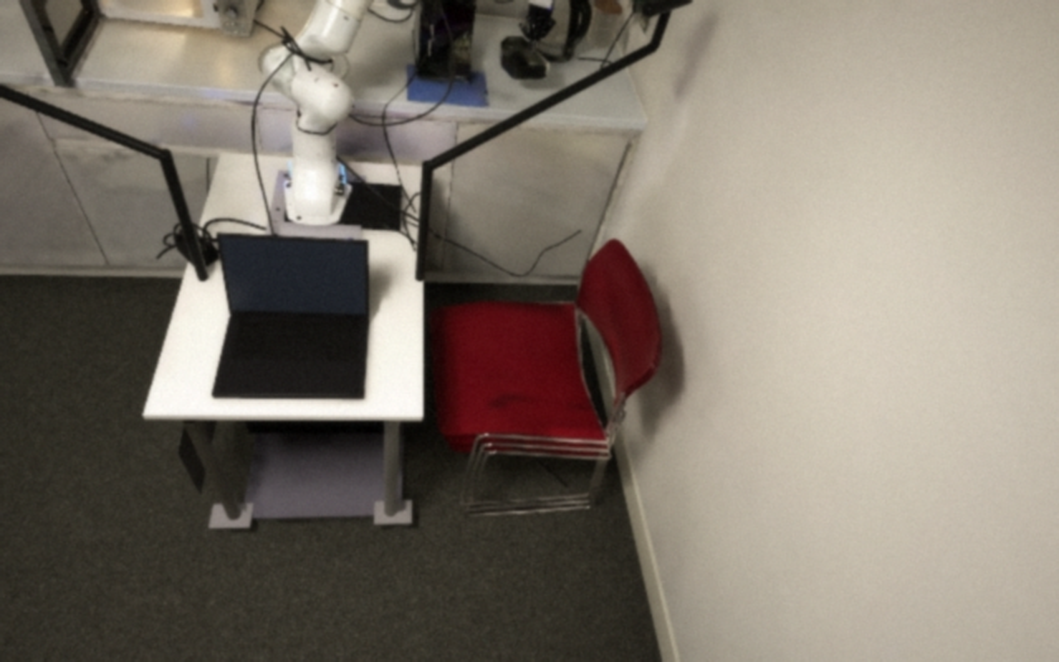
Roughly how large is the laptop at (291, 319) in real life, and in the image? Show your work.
Actual size ≈ 36.8 cm
Endpoints: (289, 398), (294, 237)
Size in the image = √((294 - 289)² + (398 - 237)²) = 161 px
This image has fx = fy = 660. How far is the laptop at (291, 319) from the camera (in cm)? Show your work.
Depth = focal length × actual size / size in the image = 660 × 36.8 / 161 = 150.9 cm
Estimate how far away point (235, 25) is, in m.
2.029
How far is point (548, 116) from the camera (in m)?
2.130
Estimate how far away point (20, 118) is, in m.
1.903
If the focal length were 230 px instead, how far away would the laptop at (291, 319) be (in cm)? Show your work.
Depth = focal length × actual size / size in the image = 230 × 36.8 / 161 = 52.6 cm
